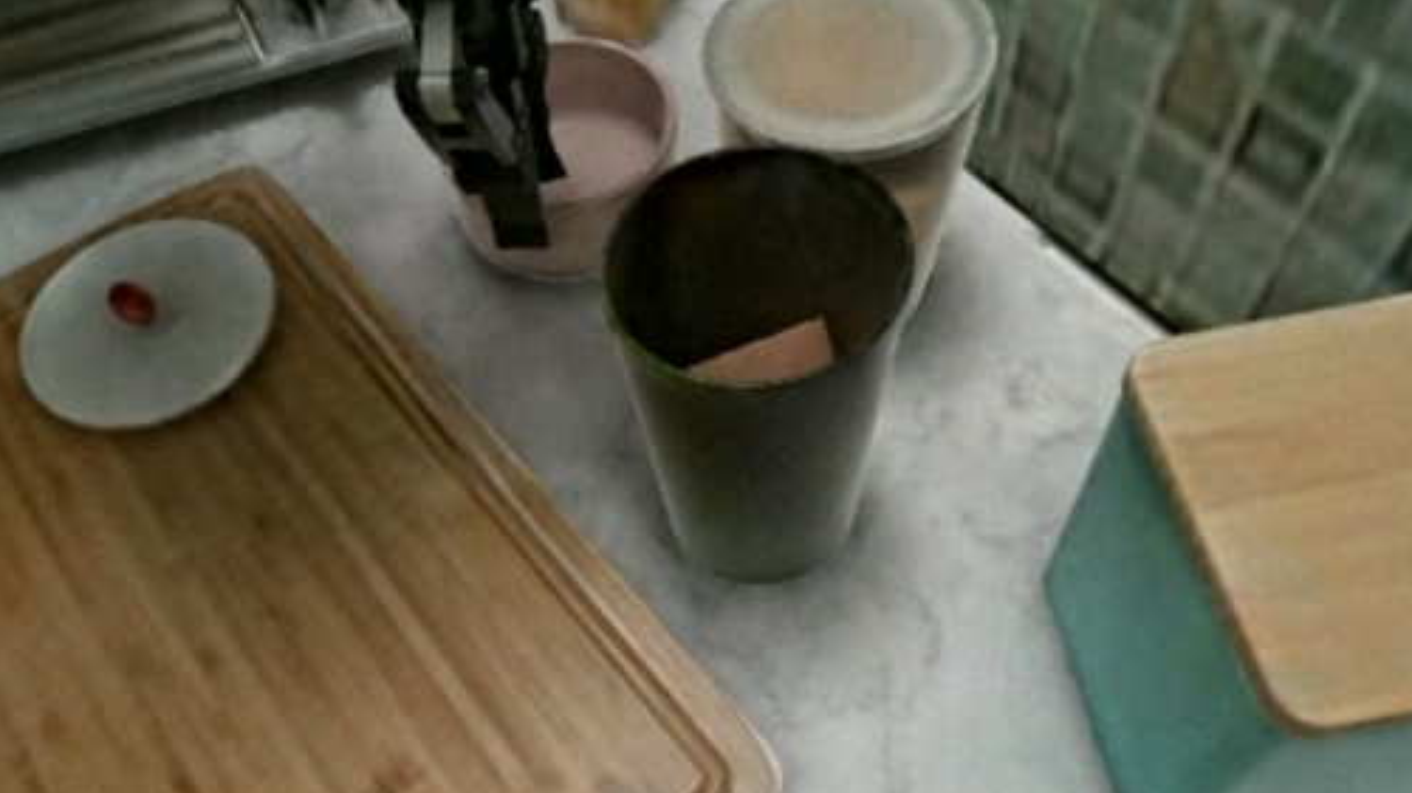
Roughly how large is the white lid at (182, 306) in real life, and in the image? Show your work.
True size: about 11.2 cm
Opposite edges: (28, 384), (267, 264)
Size in pixels = sqrt((267 - 28)^2 + (384 - 264)^2) = 267 px
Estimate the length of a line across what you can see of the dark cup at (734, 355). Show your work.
True size: about 8.8 cm
Opposite edges: (610, 324), (883, 393)
Size in pixels = sqrt((883 - 610)^2 + (393 - 324)^2) = 282 px
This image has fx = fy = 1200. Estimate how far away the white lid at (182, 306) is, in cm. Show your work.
Depth = focal length * true size / size in pixels = 1200 * 11.2 / 267 = 50.3 cm
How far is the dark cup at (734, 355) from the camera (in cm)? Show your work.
Depth = focal length * true size / size in pixels = 1200 * 8.8 / 282 = 37.4 cm
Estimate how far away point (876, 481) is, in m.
0.491
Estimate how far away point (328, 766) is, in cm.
42.7
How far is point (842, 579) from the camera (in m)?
0.470
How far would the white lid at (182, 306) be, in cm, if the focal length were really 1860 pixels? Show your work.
Depth = focal length * true size / size in pixels = 1860 * 11.2 / 267 = 78.0 cm
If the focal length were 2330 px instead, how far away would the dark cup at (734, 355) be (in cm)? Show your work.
Depth = focal length * true size / size in pixels = 2330 * 8.8 / 282 = 72.7 cm
